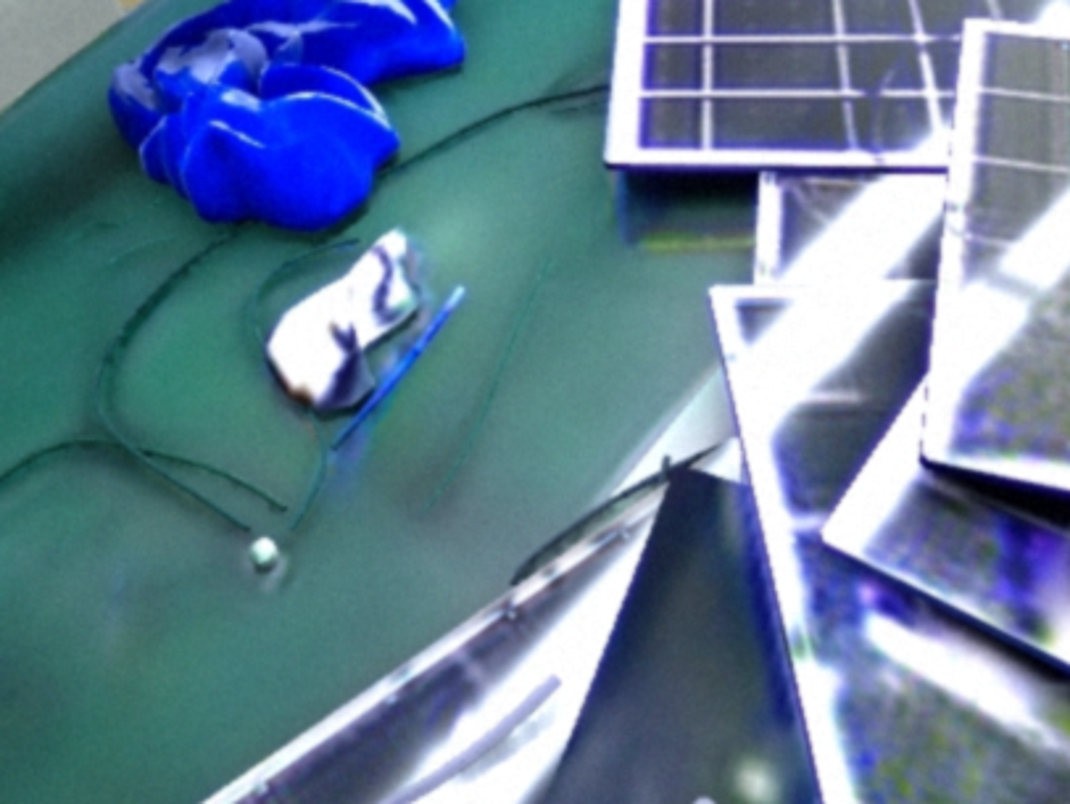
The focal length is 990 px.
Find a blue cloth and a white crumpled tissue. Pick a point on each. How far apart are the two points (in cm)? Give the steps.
Blue cloth: at (291, 127), depth ~ 40.6 cm
White crumpled tissue: at (314, 362), depth ~ 36.9 cm
Offset in the image plane ~ 10.1 cm
Depth offset = 40.6 - 36.9 = 3.7 cm
Total distance = sqrt(offset in the image plane**2 + depth offset**2) = sqrt(10.1**2 + 3.7**2) = 10.8 cm
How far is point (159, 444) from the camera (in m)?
0.38
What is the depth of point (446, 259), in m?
0.40
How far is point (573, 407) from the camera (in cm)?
34.7
